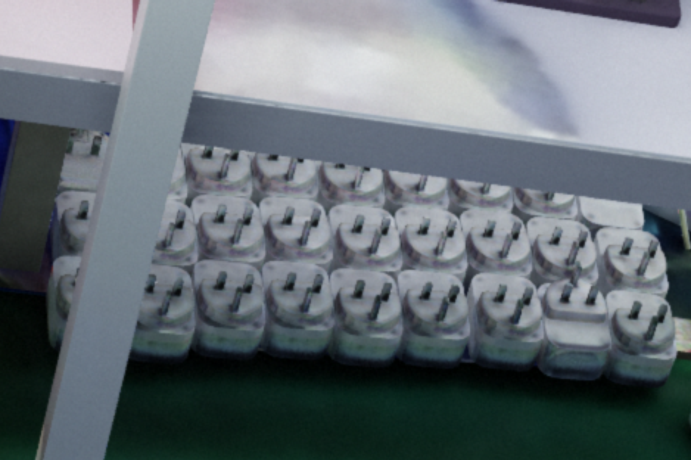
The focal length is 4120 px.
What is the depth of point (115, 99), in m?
2.68
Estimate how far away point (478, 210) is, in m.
3.46
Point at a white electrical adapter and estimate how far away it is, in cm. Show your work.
Location: (581, 350)
Endpoints: (573, 378), (575, 264)
Apparent span = sqrt((575 - 573)^2 + (378 - 264)^2) = 114 px
Actual span: about 9.5 cm
Depth = focal length * actual span / apparent span = 4120 * 9.5 / 114 = 343.3 cm
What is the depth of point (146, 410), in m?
3.25
